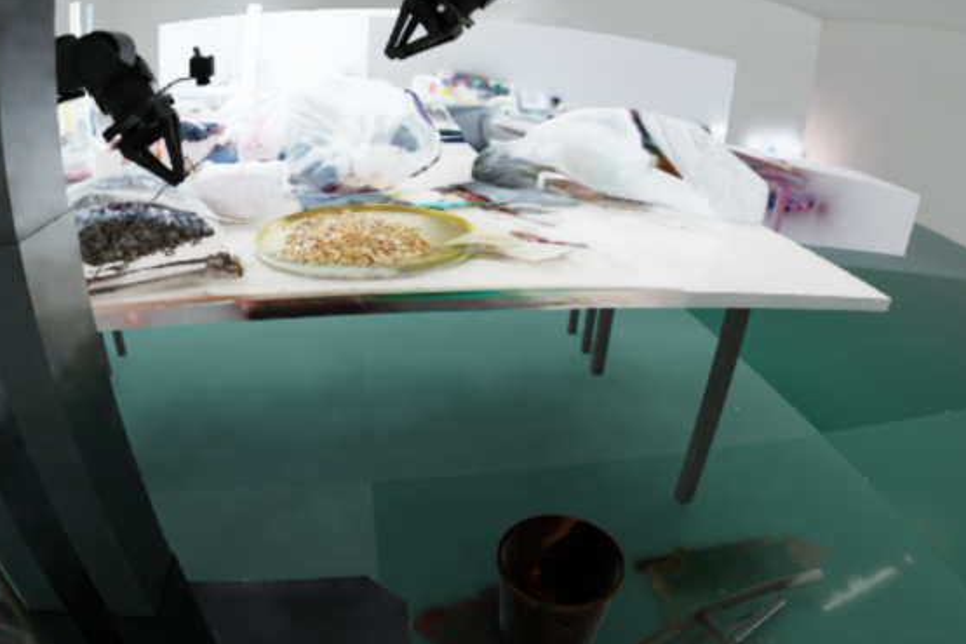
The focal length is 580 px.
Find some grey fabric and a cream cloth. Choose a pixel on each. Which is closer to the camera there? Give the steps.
Grey fabric: pixel (564, 202), depth ≈ 111.6 cm
Cream cloth: pixel (489, 237), depth ≈ 81.6 cm
Compare the depths: 81.6 < 111.6
Closer: cream cloth
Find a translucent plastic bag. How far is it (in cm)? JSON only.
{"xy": [329, 145], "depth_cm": 102.3}
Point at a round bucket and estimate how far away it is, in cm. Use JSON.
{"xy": [587, 571], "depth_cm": 113.6}
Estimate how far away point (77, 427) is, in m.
0.308
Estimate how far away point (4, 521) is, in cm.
31.6
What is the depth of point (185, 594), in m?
0.473
